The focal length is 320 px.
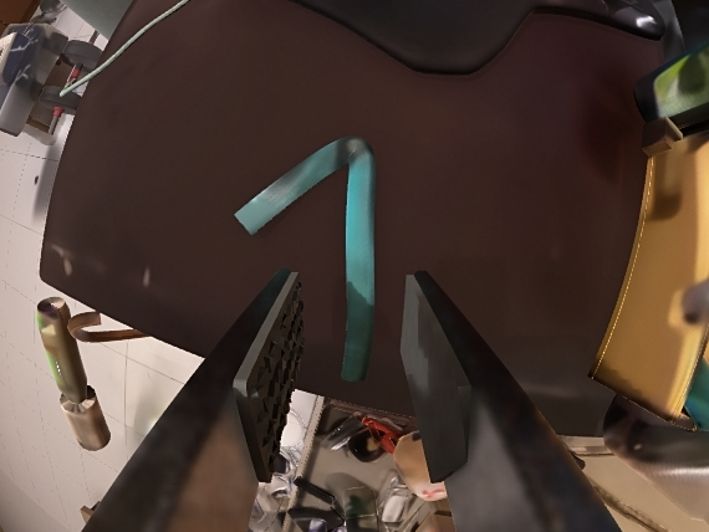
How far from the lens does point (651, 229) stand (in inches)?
4.69

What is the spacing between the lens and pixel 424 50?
0.375 ft

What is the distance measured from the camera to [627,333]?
0.384 feet

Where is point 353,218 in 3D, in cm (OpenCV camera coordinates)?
(0.0, -1.9, 12.4)

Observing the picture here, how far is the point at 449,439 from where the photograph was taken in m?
0.043

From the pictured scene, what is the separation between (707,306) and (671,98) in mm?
118

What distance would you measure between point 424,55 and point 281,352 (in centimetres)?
12.9

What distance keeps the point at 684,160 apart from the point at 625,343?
0.104 metres

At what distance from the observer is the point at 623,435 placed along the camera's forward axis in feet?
0.375

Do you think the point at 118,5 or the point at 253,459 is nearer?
the point at 253,459

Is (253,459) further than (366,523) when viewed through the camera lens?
No

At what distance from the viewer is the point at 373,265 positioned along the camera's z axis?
128 millimetres

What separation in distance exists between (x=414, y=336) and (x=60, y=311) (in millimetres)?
200

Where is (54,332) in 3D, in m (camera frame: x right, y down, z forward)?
(-0.180, 0.038, 0.129)

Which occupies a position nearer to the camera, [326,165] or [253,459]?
[253,459]

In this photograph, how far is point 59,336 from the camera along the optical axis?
5.21 inches

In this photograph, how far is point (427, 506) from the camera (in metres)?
0.393
